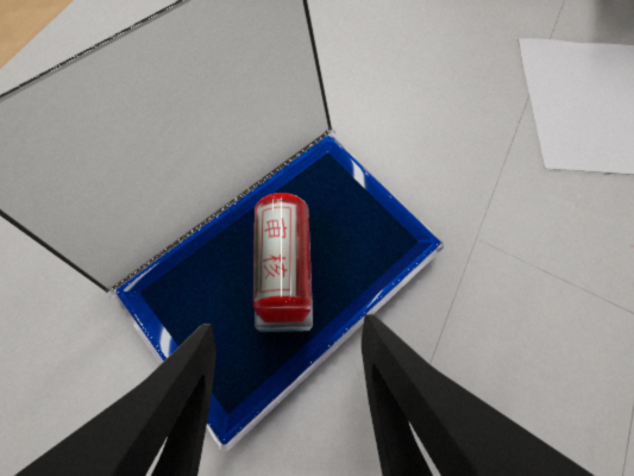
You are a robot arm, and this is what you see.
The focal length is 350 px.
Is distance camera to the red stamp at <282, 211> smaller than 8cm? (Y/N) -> N
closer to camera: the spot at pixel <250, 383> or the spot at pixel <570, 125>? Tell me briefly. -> The spot at pixel <250, 383> is the nearer one.
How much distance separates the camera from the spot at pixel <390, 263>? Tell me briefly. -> The camera is 17.1cm from the spot at pixel <390, 263>.
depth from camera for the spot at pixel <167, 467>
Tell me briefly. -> 8.7cm.
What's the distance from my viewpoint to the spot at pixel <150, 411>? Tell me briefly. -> Somewhere near 6.5cm.
